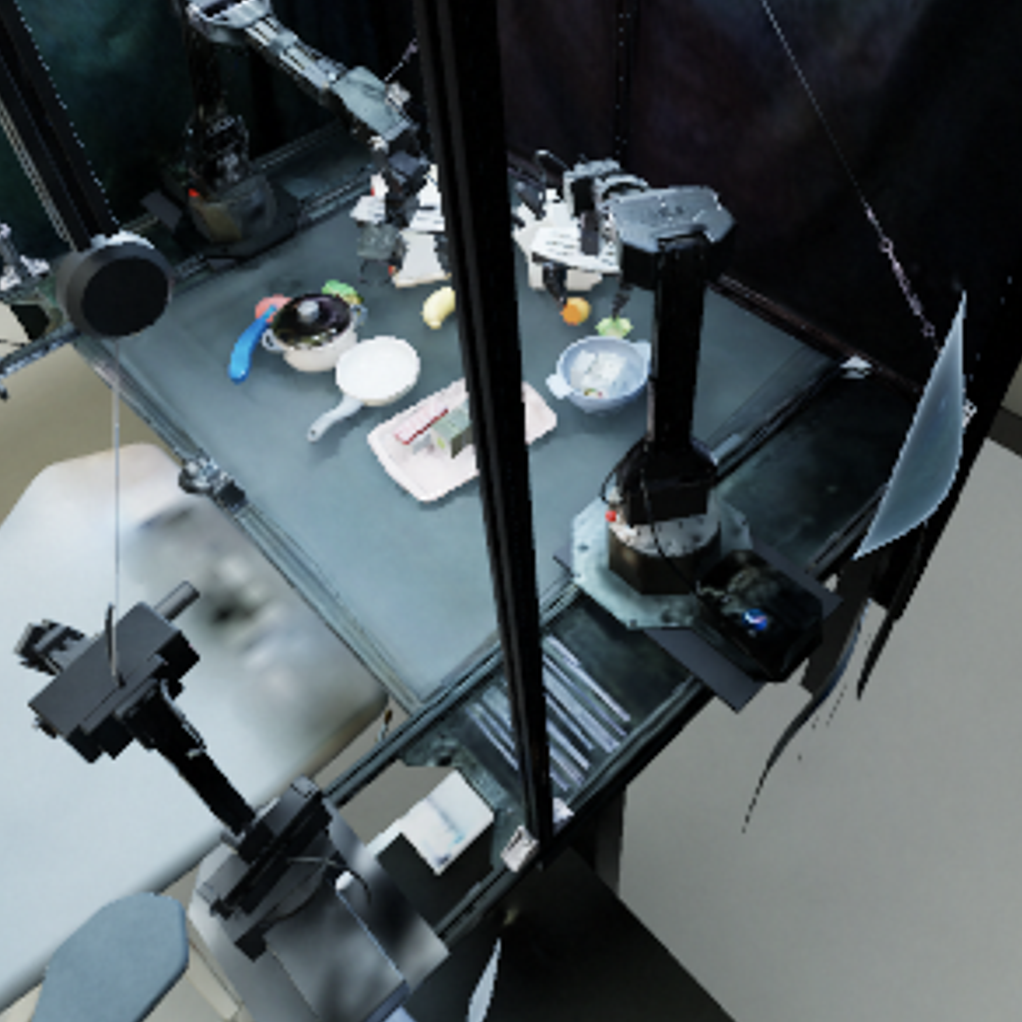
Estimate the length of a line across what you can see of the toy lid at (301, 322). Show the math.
Physical size ≈ 11.2 cm
Endpoints: (270, 322), (349, 322)
Size in the image = 349 - 270 = 79 px
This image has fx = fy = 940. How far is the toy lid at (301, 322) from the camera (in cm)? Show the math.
Distance from the camera = focal length × physical size / size in the image = 940 × 11.2 / 79 = 133.3 cm
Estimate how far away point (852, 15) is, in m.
1.035
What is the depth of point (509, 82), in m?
1.553
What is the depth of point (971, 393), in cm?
117.3
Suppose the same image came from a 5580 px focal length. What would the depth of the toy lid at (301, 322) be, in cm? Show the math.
Distance from the camera = focal length × physical size / size in the image = 5580 × 11.2 / 79 = 791.1 cm
